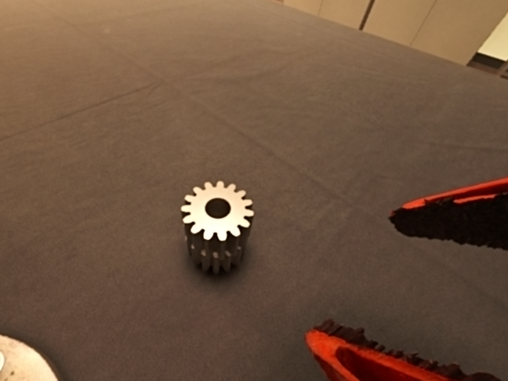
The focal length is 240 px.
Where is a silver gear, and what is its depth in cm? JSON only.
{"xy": [219, 223], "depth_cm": 13.5}
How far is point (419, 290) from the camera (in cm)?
17.3
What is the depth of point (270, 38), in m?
0.449
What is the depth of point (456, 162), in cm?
26.4
